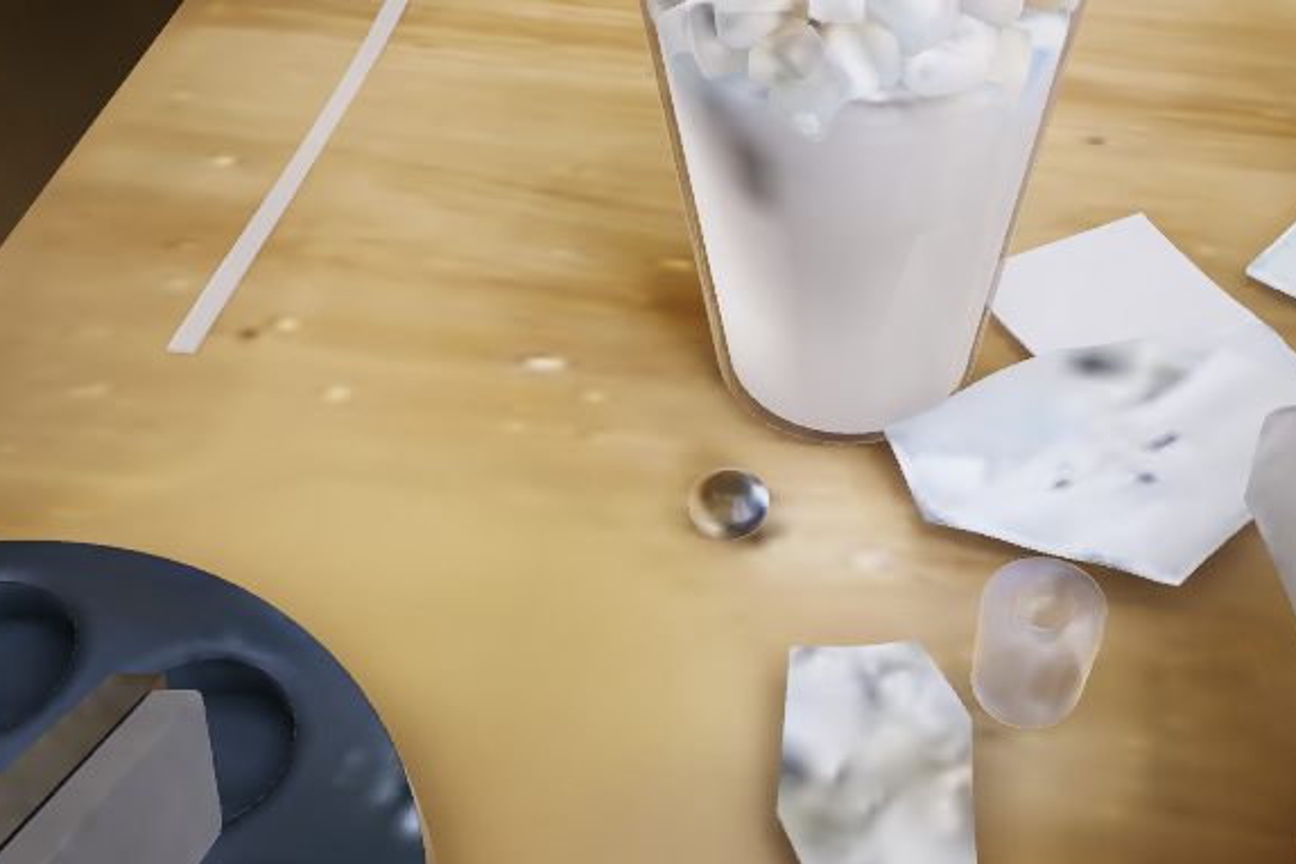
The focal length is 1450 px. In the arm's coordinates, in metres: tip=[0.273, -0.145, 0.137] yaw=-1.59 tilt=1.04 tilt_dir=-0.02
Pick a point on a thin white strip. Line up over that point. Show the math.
Thin white strip: pixel (200, 320)
Where the gripper would land: below the picture
Error right in the picture: about -0.146 m
Error up in the picture: about 0.213 m
Picture right, in the arm's axes = (cos(yaw), sin(yaw)) = (cos(-1.59), sin(-1.59)) = (-0.019, -1.000)
Picture up, in the arm's axes = (-sin(yaw), cos(yaw)) = (1.000, -0.019)
Move = error right * picture right + error up * picture up = -0.146 * (-0.019, -1.000) + 0.213 * (1.000, -0.019) = (0.216, 0.142) m
Goal = tip + move = (0.273, -0.145) + (0.216, 0.142) = (0.489, -0.003) m
Distance to move = sqrt(0.216^2 + 0.142^2) = 0.258 m
Already lined up (within 0.02 m)? 0.258 >= 0.02, so no
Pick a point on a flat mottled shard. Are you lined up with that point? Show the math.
Flat mottled shard: pixel (894, 813)
Where the gripper would land: below the picture
Error right in the picture: about 0.018 m
Error up in the picture: about 0.075 m
Picture right, in the arm's axes = (cos(yaw), sin(yaw)) = (cos(-1.59), sin(-1.59)) = (-0.019, -1.000)
Picture up, in the arm's axes = (-sin(yaw), cos(yaw)) = (1.000, -0.019)
Move = error right * picture right + error up * picture up = 0.018 * (-0.019, -1.000) + 0.075 * (1.000, -0.019) = (0.075, -0.019) m
Goal = tip + move = (0.273, -0.145) + (0.075, -0.019) = (0.348, -0.164) m
Distance to move = sqrt(0.075^2 + (-0.019)^2) = 0.077 m
Lined up (within 0.02 m)? 0.077 >= 0.02, so no
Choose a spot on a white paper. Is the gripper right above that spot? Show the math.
White paper: pixel (1113, 358)
Where the gripper would land: below the picture
Error right in the picture: about 0.073 m
Error up in the picture: about 0.195 m
Picture right, in the arm's axes = (cos(yaw), sin(yaw)) = (cos(-1.59), sin(-1.59)) = (-0.019, -1.000)
Picture up, in the arm's axes = (-sin(yaw), cos(yaw)) = (1.000, -0.019)
Move = error right * picture right + error up * picture up = 0.073 * (-0.019, -1.000) + 0.195 * (1.000, -0.019) = (0.194, -0.077) m
Goal = tip + move = (0.273, -0.145) + (0.194, -0.077) = (0.467, -0.222) m
Distance to move = sqrt(0.194^2 + (-0.077)^2) = 0.209 m
Lined up (within 0.02 m)? 0.209 >= 0.02, so no
